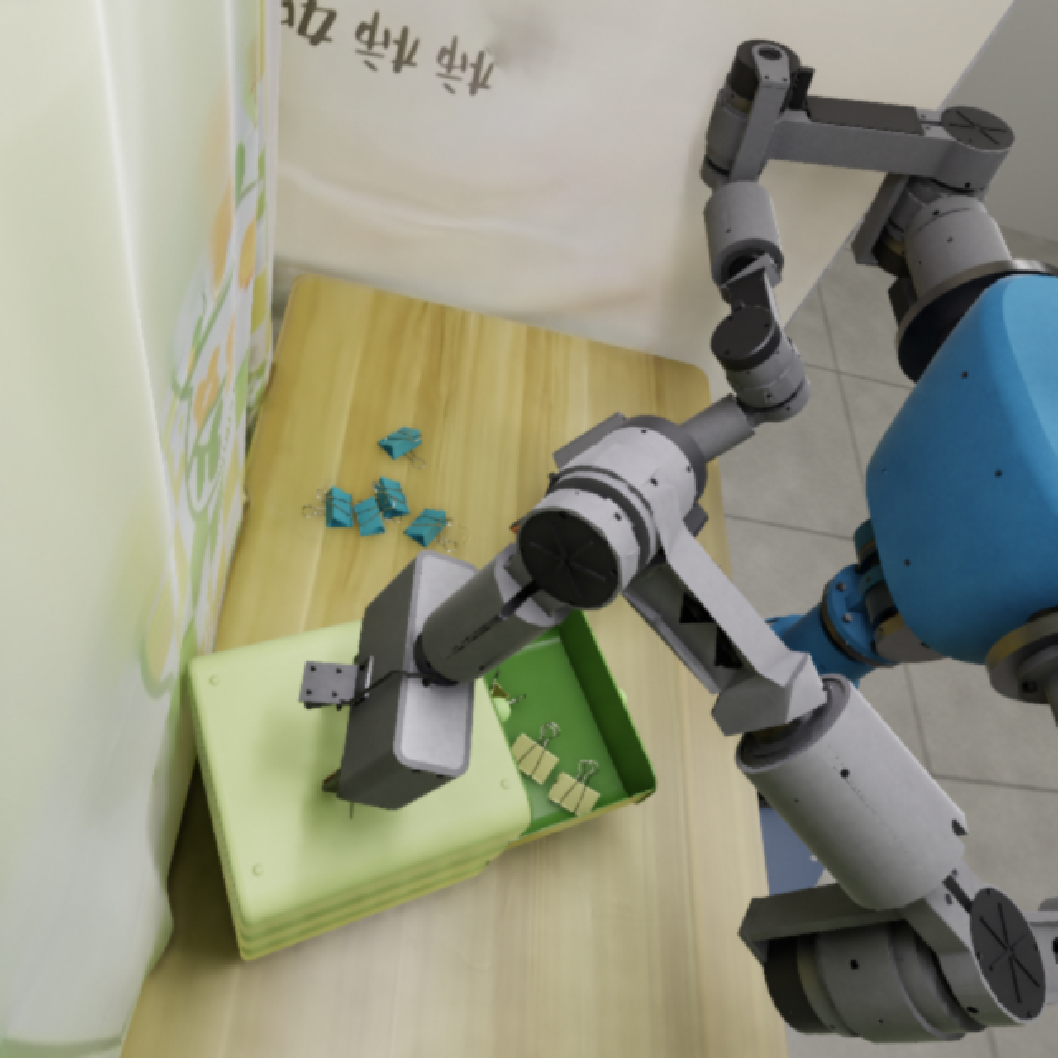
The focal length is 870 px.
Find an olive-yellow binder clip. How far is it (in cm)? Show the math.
Pixel: (581, 795)
Endpoints: (565, 809), (593, 760)
Apparent size = √((593 - 565)² + (809 - 760)²) = 56 px
True size ≈ 5.5 cm
Depth = focal length × true size / apparent size = 870 × 5.5 / 56 = 85.4 cm
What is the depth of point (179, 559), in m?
0.524
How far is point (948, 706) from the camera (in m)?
2.012
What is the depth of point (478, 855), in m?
0.695
